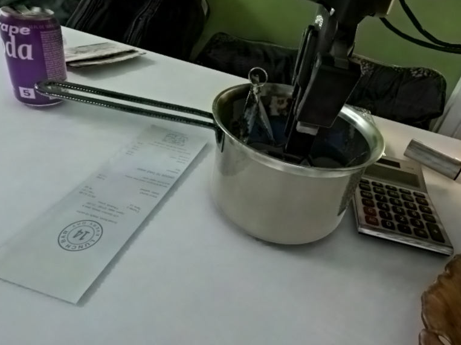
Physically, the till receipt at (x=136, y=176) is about 23.7 cm in length.
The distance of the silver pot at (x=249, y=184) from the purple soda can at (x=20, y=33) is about 34.2 cm.
